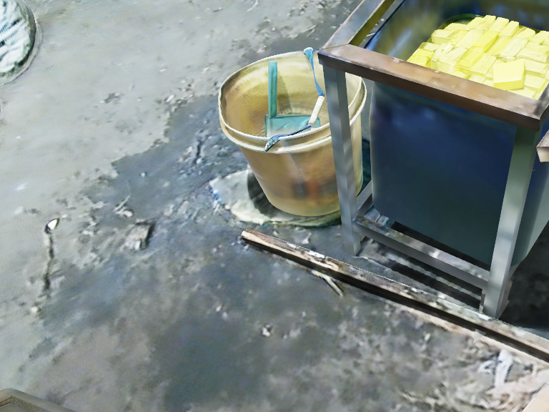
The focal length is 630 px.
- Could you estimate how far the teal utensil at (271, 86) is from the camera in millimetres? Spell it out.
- One thousand two hundred fifty-five millimetres
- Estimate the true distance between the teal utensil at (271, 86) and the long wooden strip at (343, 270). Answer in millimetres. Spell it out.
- Three hundred eighty-seven millimetres
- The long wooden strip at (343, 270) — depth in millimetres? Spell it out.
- One thousand one hundred eighty-two millimetres
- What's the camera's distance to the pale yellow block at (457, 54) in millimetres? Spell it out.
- Nine hundred ninety-three millimetres
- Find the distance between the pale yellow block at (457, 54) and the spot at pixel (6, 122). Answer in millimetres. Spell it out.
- One thousand two hundred fifty-three millimetres
